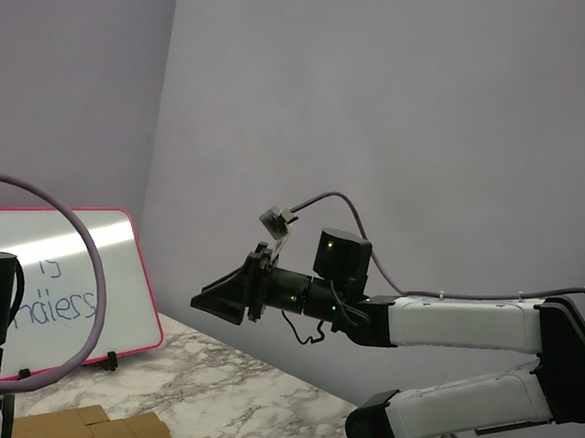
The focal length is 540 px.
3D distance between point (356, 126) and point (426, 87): 15.4 centimetres
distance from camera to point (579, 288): 59.8 centimetres
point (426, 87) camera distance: 99.7 centimetres
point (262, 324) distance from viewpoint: 119.8 centimetres
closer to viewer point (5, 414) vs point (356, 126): Point (5, 414)
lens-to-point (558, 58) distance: 89.1 centimetres
